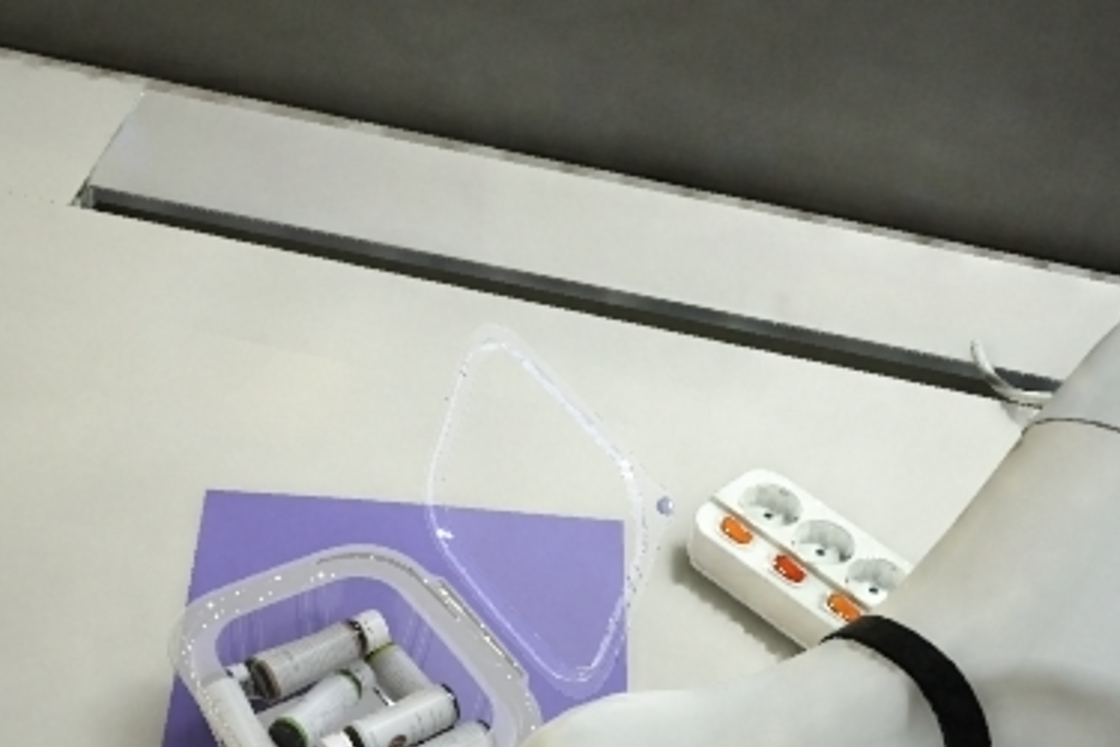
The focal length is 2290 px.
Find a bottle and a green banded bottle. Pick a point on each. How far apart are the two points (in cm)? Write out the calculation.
Bottle: pixel (309, 667), depth ≈ 126.5 cm
Green banded bottle: pixel (359, 676), depth ≈ 128.4 cm
Difference in the image plane ≈ 2.8 cm
Depth difference = 128.4 − 126.5 = 1.9 cm
Total distance = √(difference in the image plane² + depth difference²) = √(2.8² + 1.9²) = 3.4 cm
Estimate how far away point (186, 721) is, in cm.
127.8
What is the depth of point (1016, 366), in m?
1.603
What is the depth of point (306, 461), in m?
1.455
